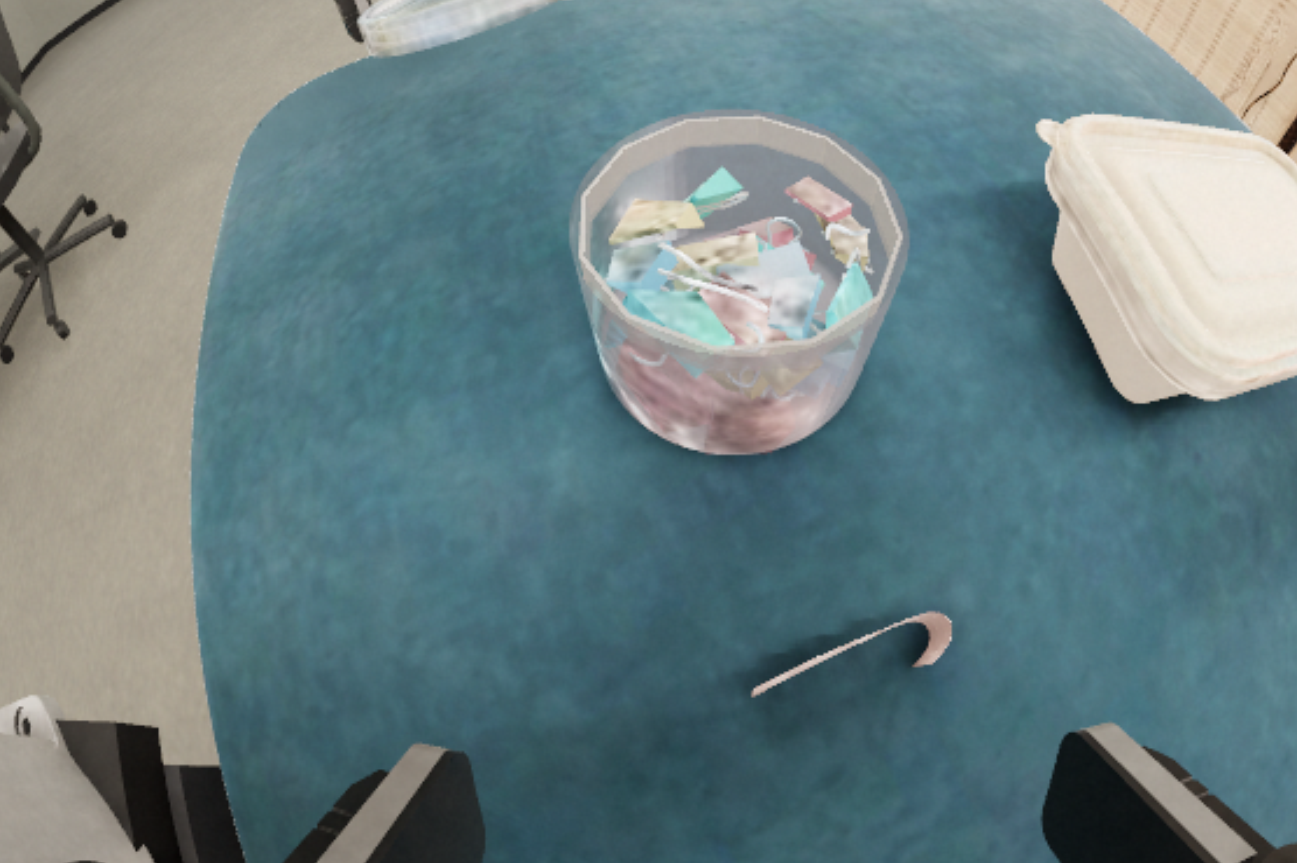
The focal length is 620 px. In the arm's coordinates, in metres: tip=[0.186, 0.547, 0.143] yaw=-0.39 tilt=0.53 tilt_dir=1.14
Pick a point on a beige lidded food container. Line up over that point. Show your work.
Beige lidded food container: at (1172, 374)
Where the gripper would land: (738, 744)
Gap right in the image ≈ 0.142 m
Gap up in the image ≈ 0.098 m
Image right, in the arm's axes = (cos(yaw), sin(yaw)) = (cos(-0.39), sin(-0.39)) = (0.925, -0.380)
Image up, in the arm's axes = (-sin(yaw), cos(yaw)) = (0.380, 0.925)
Move = gap right × image right + gap up × image up = 0.142 × (0.925, -0.380) + 0.098 × (0.380, 0.925) = (0.169, 0.037) m
New position = tip + move = (0.186, 0.547) + (0.169, 0.037) = (0.355, 0.584) m
Distance to move = √(0.169² + 0.037²) = 0.173 m
Lined up already (within 0.02 m)? 0.173 ≥ 0.02, so no
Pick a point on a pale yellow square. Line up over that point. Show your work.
Pale yellow square: at (665, 220)
Where the gripper would land: (738, 744)
Gap right in the image ≈ -0.024 m
Gap up in the image ≈ 0.145 m
Image right, in the arm's axes = (cos(yaw), sin(yaw)) = (cos(-0.39), sin(-0.39)) = (0.925, -0.380)
Image up, in the arm's axes = (-sin(yaw), cos(yaw)) = (0.380, 0.925)
Move = gap right × image right + gap up × image up = -0.024 × (0.925, -0.380) + 0.145 × (0.380, 0.925) = (0.033, 0.143) m
New position = tip + move = (0.186, 0.547) + (0.033, 0.143) = (0.219, 0.690) m
Distance to move = √(0.033² + 0.143²) = 0.147 m
Lined up already (within 0.02 m)? 0.147 ≥ 0.02, so no
